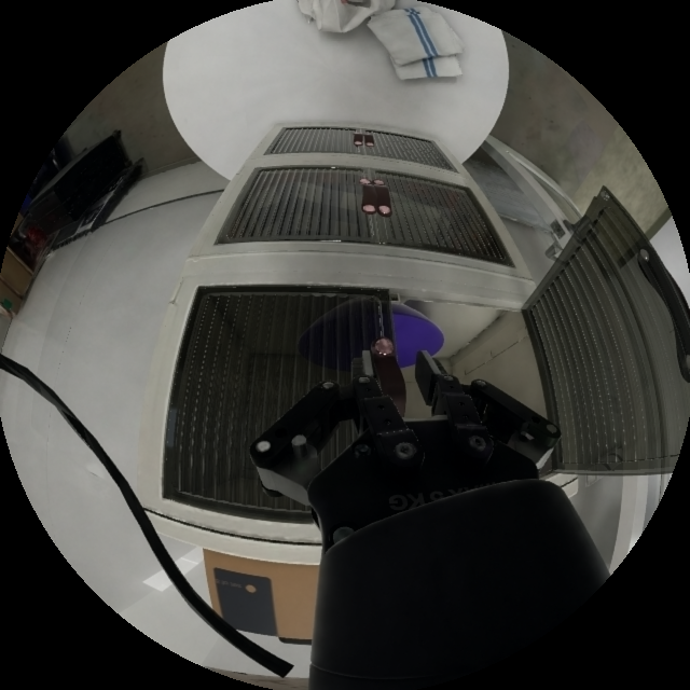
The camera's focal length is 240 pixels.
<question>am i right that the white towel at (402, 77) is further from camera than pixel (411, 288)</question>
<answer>yes</answer>
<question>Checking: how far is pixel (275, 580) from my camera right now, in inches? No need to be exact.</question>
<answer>5in</answer>
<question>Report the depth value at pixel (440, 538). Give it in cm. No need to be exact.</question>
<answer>3cm</answer>
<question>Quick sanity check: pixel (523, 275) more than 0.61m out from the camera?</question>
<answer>no</answer>
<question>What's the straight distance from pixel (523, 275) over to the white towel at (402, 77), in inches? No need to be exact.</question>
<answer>21in</answer>
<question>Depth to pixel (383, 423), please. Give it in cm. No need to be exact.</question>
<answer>8cm</answer>
